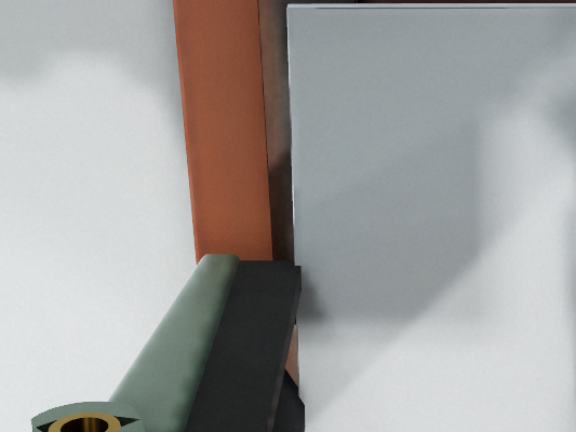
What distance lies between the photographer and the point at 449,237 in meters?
0.182

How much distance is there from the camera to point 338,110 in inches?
7.02

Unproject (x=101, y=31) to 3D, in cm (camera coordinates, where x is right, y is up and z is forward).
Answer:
(-2.5, 2.4, 20.7)

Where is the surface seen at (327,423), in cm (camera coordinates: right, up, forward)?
(0.5, -2.6, 19.1)

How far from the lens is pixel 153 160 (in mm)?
215

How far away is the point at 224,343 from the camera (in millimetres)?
164

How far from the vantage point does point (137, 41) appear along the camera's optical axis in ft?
0.679

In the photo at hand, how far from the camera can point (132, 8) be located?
0.205 m

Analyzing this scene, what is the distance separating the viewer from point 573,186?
0.587ft

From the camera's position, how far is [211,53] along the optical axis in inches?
7.53

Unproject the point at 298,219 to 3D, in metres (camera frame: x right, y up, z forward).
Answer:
(0.001, 0.000, 0.183)

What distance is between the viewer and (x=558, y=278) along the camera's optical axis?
7.20 inches
